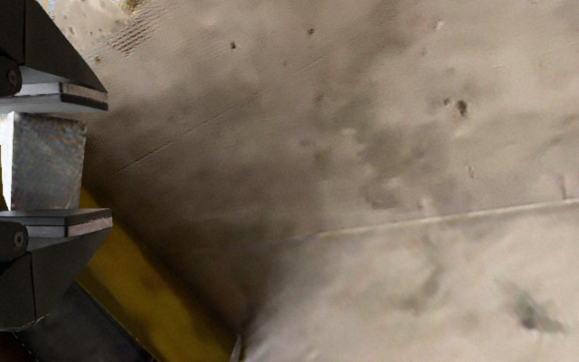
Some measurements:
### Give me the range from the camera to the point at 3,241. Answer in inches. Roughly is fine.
5 in

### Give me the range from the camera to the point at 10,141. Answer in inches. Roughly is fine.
6 in

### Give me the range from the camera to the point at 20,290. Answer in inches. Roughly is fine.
5 in

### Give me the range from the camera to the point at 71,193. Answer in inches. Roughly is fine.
7 in

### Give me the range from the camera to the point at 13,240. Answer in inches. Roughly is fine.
5 in

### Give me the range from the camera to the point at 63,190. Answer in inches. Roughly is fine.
7 in

